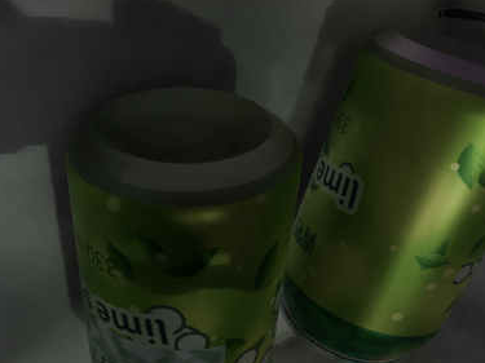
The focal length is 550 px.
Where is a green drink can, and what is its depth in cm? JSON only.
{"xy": [204, 209], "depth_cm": 12.7}
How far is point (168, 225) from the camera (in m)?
0.129
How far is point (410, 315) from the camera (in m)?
0.187
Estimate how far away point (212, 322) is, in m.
0.148
